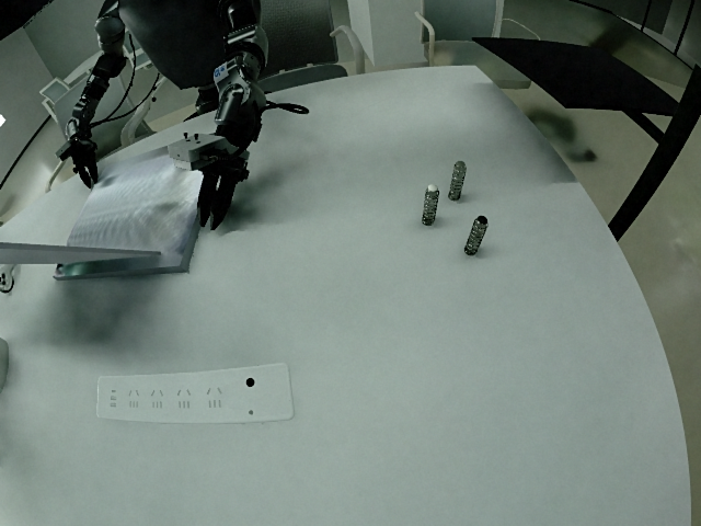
Query: Estimate how far from the lens the point at (x=519, y=455) is. Report lengths in cm. Number only.
Result: 22.3
Query: Estimate how far from the lens the white socket strip at pixel (x=271, y=391) is. Report lengths in cm. Number only.
Result: 28.4
Query: Estimate how far from the lens the point at (x=627, y=89) is. Report lengths in cm. Number only.
Result: 28.6
Query: Estimate how far from the lens the point at (x=435, y=20) is. Report lengths in cm. Number only.
Result: 116.6
Query: Estimate how far from the lens the point at (x=89, y=367) is. Report lengths in cm. Number only.
Result: 31.5
Query: Estimate how far from the lens the point at (x=357, y=93) is. Report lengths in cm. Number only.
Result: 53.6
Query: Give the depth of the point at (x=134, y=264) relative to the camera. Report lengths in cm. Number only.
Result: 37.0
Query: Depth reading at the point at (x=630, y=201), in cm? Number only.
Result: 34.5
